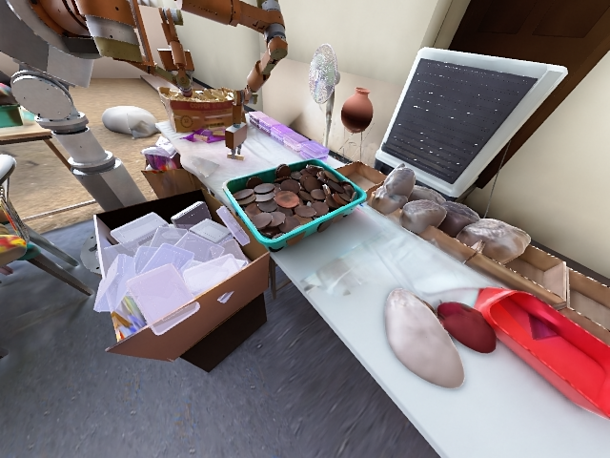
In the comparison between the red plastic container at column 510, row 312 and the translucent plastic box at column 159, row 307, the closer to the camera is the translucent plastic box.
The spot at pixel column 496, row 148 is at a depth of 1142 mm.
The range from the camera to the spot at pixel column 236, row 19 is 494 mm.
Depth-wise, the spot at pixel column 52, row 268 exceeds the spot at pixel column 198, row 426 by 140 mm.
